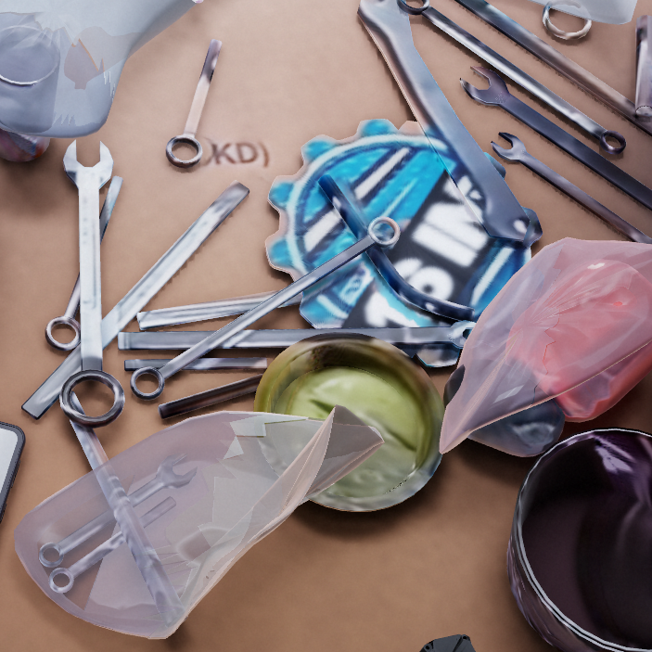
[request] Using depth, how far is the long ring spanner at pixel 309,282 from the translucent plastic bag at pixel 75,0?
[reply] Approximately 0.9 feet.
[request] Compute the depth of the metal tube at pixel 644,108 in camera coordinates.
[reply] Approximately 4.4 feet.
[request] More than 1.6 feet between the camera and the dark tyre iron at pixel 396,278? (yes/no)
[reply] Yes.
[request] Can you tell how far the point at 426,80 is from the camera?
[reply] Approximately 4.3 feet.
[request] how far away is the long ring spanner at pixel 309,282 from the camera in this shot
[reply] Approximately 3.9 feet.
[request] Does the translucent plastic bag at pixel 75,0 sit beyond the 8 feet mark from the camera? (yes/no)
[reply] No.
